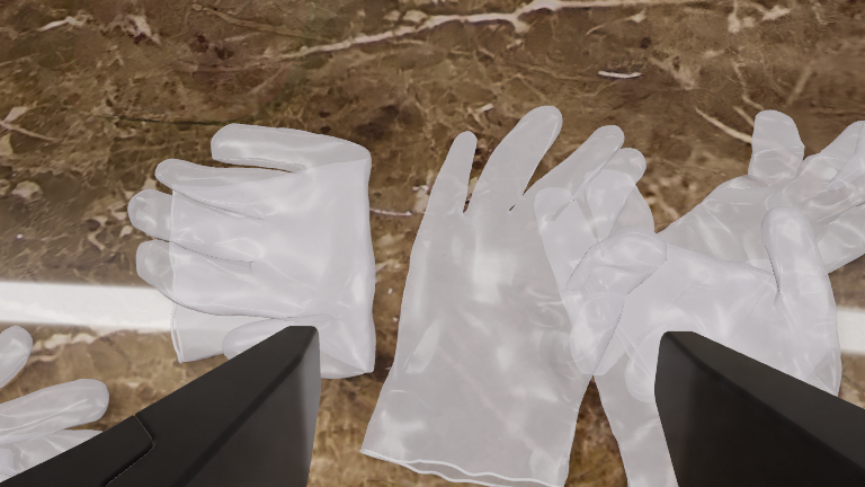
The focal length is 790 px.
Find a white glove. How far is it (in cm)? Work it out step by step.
Location: (269, 236)
Endpoints: (136, 253), (372, 249)
Size in pixels = √((372 - 136)² + (253 - 249)²) = 236 px
Physical size ≈ 12.3 cm
Depth = focal length · physical size / size in pixels = 790 · 12.3 / 236 = 41.2 cm
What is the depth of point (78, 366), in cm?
40.4
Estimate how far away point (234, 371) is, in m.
0.088
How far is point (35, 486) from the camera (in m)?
0.061
